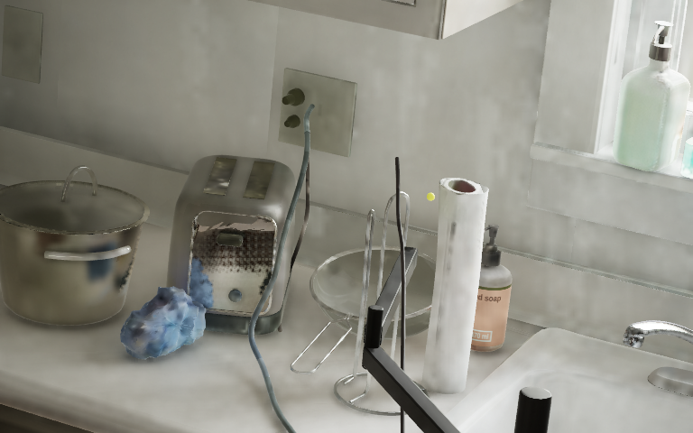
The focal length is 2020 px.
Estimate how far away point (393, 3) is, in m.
2.52
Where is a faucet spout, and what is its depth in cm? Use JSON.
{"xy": [645, 328], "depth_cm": 248.5}
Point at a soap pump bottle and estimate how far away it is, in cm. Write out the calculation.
Location: (648, 88)
Edge pixels: (641, 170), (659, 61)
Apparent size = sqrt((659 - 641)**2 + (170 - 61)**2) = 110 px
True size ~ 14.9 cm
Depth = focal length * true size / apparent size = 2020 * 14.9 / 110 = 273.6 cm
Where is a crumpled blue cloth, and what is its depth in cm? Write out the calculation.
Location: (153, 336)
Edge pixels: (132, 356), (192, 300)
Apparent size = sqrt((192 - 132)**2 + (356 - 300)**2) = 82 px
True size ~ 11.0 cm
Depth = focal length * true size / apparent size = 2020 * 11.0 / 82 = 271.0 cm
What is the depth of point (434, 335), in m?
2.60
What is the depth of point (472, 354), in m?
2.76
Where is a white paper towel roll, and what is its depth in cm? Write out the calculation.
Location: (461, 211)
Edge pixels: (445, 394), (464, 178)
Apparent size = sqrt((464 - 445)**2 + (394 - 178)**2) = 217 px
True size ~ 28.3 cm
Depth = focal length * true size / apparent size = 2020 * 28.3 / 217 = 263.4 cm
